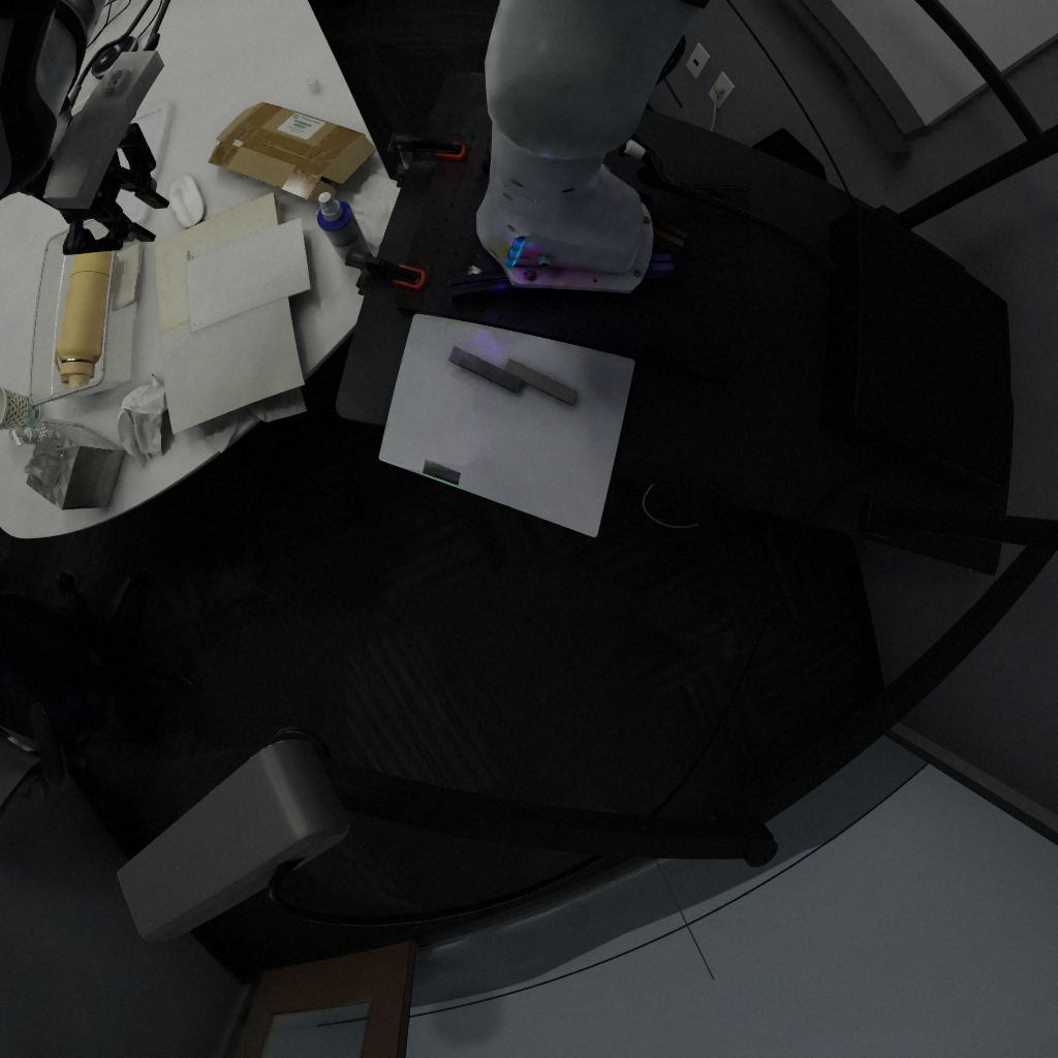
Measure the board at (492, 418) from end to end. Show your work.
Real span ≈ 28.7 cm
Opposite edges: (392, 395), (616, 448)
Apparent span = √((616 − 392)² + (448 − 395)²) = 230 px
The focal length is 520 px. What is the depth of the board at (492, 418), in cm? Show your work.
Distance = focal length × real span / apparent span = 520 × 28.7 / 230 = 64.9 cm
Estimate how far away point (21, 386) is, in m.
0.681
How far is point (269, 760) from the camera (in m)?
0.172
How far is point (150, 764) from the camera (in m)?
1.469
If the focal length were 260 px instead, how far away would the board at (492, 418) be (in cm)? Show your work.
Distance = focal length × real span / apparent span = 260 × 28.7 / 230 = 32.4 cm
